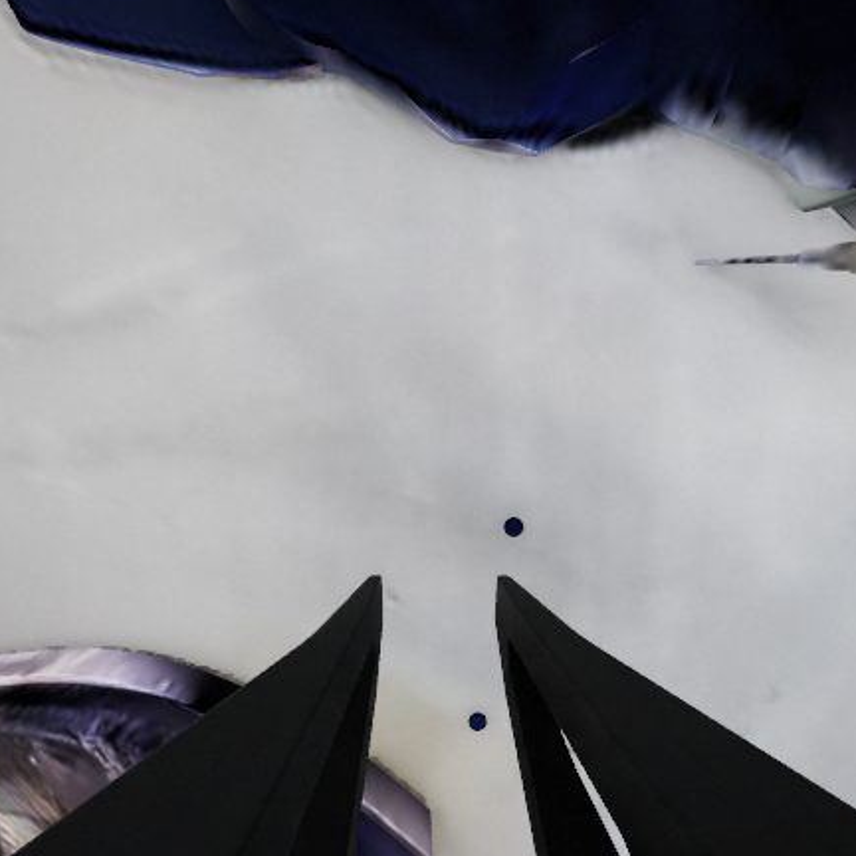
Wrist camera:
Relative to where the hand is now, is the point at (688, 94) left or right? right
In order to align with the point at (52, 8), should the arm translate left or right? left
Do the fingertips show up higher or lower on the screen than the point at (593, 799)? higher
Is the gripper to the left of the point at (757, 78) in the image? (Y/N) Y
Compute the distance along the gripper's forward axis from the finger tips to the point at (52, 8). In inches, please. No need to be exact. 3 inches
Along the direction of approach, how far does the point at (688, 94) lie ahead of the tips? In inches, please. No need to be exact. 3 inches
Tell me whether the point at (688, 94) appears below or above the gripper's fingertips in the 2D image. above
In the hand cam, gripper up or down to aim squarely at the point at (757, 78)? up
